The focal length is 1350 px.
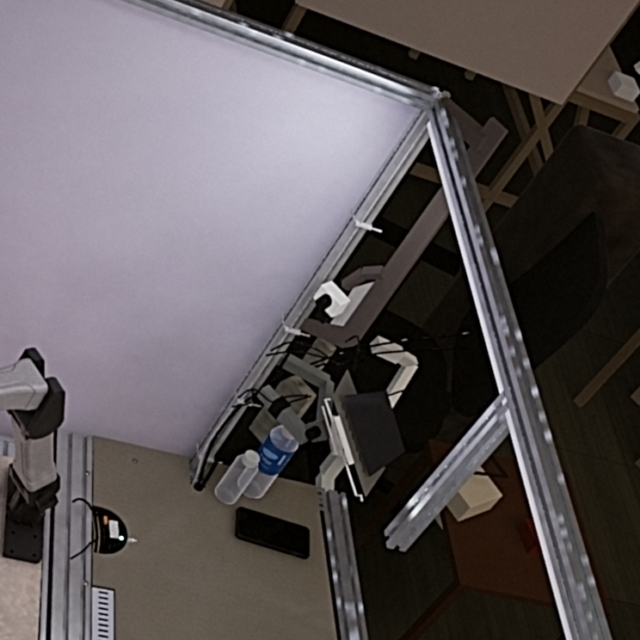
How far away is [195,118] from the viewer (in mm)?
2121

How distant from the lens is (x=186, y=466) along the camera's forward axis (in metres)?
2.684

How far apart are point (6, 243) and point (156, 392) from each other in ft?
1.497

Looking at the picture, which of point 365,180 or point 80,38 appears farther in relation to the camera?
point 365,180

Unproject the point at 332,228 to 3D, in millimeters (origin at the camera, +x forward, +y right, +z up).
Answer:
(2317, 21, 157)

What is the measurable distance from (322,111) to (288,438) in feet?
2.367

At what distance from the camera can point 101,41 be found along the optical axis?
6.575 ft

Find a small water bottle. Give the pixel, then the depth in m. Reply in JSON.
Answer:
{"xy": [240, 467], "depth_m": 2.600}

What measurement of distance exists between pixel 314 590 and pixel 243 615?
0.588 feet

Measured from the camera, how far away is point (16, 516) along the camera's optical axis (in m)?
2.383

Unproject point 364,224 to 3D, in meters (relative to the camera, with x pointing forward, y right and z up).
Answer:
(2.271, 0.074, 0.159)

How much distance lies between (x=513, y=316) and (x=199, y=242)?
0.706 metres

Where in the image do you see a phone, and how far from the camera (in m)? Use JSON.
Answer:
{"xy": [284, 541], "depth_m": 2.654}

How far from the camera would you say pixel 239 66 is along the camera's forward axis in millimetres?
2062

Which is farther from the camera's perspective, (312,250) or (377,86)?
(312,250)

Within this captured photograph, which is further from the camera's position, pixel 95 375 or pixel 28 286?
pixel 95 375

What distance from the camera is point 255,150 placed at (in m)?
2.179

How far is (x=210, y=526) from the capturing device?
2.608 m

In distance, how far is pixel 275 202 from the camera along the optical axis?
2262 millimetres
